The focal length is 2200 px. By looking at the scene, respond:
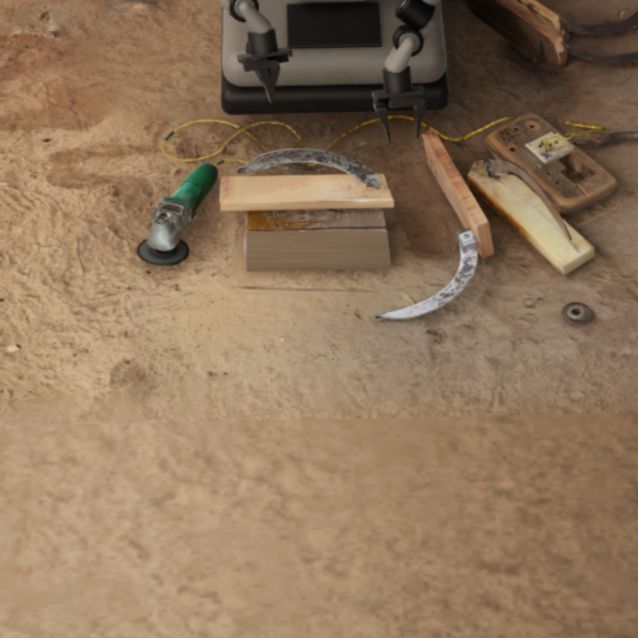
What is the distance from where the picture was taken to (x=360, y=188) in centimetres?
442.9

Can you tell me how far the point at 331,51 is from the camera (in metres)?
4.632

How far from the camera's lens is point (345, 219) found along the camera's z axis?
4.406m

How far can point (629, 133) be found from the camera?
470.6 cm

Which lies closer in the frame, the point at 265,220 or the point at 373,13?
the point at 265,220

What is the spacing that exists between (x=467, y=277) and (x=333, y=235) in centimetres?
27.9

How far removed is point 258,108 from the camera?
15.394 feet

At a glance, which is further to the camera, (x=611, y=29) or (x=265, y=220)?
(x=611, y=29)

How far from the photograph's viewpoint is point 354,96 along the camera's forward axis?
4679mm

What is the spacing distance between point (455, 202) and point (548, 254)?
22.6 cm

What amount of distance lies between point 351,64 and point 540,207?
0.505 m

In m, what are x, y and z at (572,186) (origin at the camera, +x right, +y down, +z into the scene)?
(0.524, -0.274, 4.548)

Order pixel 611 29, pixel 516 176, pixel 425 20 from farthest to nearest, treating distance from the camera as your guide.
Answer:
pixel 611 29
pixel 516 176
pixel 425 20

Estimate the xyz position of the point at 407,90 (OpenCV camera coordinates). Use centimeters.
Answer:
(17.6, -45.4, 436.3)

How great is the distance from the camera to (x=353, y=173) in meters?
4.408

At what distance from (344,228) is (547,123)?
583mm

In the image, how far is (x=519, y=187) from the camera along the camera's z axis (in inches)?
179.99
